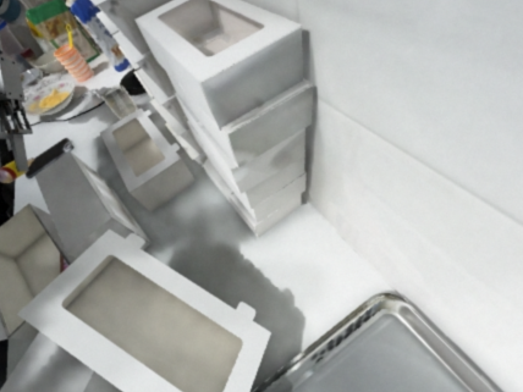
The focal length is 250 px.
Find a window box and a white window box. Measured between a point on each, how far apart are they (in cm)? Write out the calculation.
Window box: pixel (231, 78), depth ≈ 21.4 cm
White window box: pixel (185, 375), depth ≈ 26.4 cm
Gap across the image ≈ 30.1 cm
Depth gap = 26.4 - 21.4 = 5.0 cm
Total distance = sqrt(gap across the image^2 + depth gap^2) = sqrt(30.1^2 + 5.0^2) = 30.5 cm
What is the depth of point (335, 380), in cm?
32.0
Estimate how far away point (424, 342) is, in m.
0.322
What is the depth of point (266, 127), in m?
0.260
